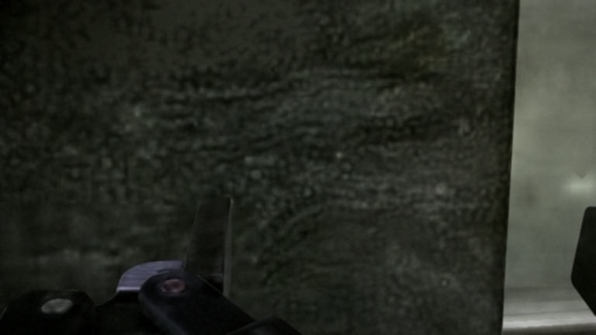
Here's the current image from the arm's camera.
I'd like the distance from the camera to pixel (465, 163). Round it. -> 24cm
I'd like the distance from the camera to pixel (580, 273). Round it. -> 16cm
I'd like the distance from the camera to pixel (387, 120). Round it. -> 24cm
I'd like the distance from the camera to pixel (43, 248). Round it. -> 23cm
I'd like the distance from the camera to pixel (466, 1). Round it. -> 23cm
